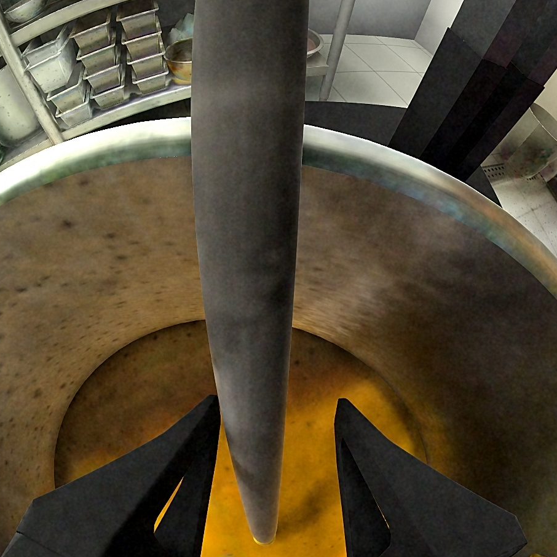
depth at pixel (55, 52): 42.8 centimeters
range to pixel (521, 418): 10.9 centimeters
depth to the long ladle at (256, 280): 5.6 centimeters
depth at pixel (32, 493): 14.6 centimeters
pixel (479, 158) range from camera: 39.8 centimeters
distance camera to pixel (103, 214): 8.9 centimeters
proximity winner pixel (505, 163) vs pixel (7, 96): Pixel (7, 96)
3D dist the long ladle at (256, 280) to pixel (32, 493): 29.0 centimeters
